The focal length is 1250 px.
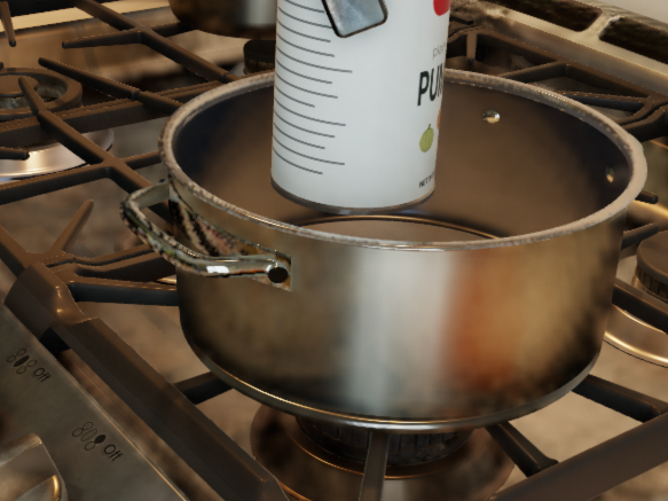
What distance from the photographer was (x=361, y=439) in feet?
1.972

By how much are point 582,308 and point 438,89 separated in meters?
0.111

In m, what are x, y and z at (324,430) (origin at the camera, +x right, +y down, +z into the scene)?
(-0.005, 0.087, 0.612)

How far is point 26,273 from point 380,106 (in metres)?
0.228

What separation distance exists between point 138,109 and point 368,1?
434 mm

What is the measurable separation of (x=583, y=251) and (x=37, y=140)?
0.459 meters

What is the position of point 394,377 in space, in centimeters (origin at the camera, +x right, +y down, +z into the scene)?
(2.4, 5.1, 50.7)

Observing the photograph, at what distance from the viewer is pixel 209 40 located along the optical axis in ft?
3.950

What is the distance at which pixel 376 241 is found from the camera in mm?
476

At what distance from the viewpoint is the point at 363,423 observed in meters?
0.521

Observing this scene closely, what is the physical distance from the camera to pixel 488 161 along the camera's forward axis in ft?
2.202

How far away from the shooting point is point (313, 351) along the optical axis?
0.509 metres

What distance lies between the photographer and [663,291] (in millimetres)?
746

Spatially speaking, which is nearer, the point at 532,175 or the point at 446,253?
the point at 446,253

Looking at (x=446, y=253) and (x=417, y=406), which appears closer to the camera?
(x=446, y=253)

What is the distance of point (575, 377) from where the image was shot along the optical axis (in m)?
0.557

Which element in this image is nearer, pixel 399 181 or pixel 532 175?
pixel 399 181
